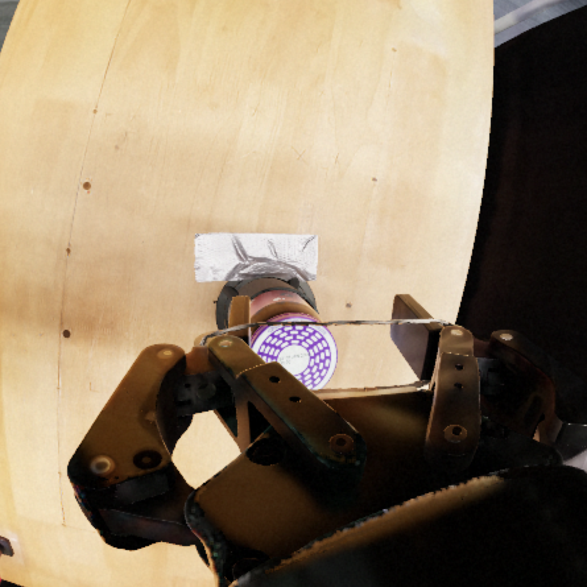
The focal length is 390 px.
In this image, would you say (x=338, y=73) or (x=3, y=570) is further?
(x=3, y=570)

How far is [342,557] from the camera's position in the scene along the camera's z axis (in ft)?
0.119

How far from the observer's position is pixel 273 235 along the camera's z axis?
386mm

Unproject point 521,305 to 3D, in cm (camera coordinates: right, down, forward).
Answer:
(40.3, 2.6, 60.1)

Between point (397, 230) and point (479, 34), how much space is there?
0.982 ft

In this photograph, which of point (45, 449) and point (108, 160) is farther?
point (45, 449)

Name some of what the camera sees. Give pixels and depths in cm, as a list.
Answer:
- black taped holder (240,261): 38.5 cm

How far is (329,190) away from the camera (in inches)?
15.31

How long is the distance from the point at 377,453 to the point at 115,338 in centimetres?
35.8

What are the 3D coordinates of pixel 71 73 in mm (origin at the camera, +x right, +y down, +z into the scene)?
(-227, -229, 307)

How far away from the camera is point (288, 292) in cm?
33.5

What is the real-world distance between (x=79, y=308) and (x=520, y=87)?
0.926 m

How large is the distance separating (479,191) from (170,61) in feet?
1.260

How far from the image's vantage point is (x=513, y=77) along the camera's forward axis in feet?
2.244

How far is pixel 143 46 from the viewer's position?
1.043 ft

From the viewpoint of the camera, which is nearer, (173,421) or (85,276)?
(173,421)

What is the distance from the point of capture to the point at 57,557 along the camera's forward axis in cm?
41.5

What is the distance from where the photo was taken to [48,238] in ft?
1.108
